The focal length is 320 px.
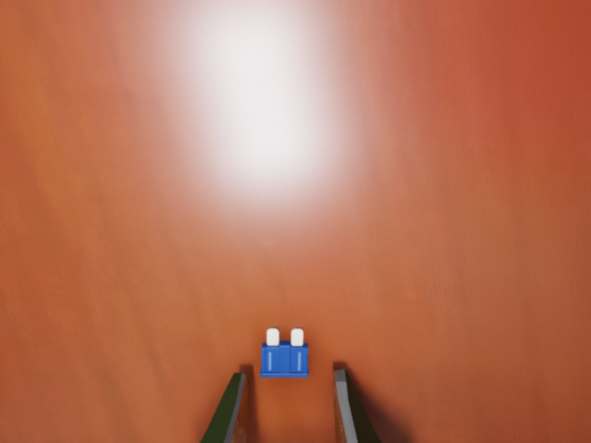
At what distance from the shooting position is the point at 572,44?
113 mm

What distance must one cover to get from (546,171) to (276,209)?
0.102 meters

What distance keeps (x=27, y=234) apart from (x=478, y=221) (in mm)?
171

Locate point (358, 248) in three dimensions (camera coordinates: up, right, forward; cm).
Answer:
(-1.1, 2.4, 12.4)

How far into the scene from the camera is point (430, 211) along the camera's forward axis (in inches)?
4.83

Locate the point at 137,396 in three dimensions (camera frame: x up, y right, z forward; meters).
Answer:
(-0.072, -0.065, 0.133)

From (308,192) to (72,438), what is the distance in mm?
143

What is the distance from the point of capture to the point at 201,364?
0.431 ft

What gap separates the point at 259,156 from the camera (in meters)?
0.118

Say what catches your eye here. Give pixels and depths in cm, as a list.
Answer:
- blue fuse (282, 353): 12.6 cm

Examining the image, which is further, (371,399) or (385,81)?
(371,399)

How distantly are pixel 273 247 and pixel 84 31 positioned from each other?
0.099 metres

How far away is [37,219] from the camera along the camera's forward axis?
120mm

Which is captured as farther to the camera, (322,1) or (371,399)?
(371,399)

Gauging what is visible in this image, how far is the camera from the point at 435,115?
11.7 centimetres

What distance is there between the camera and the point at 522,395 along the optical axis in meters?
0.137

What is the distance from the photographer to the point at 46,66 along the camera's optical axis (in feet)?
0.365
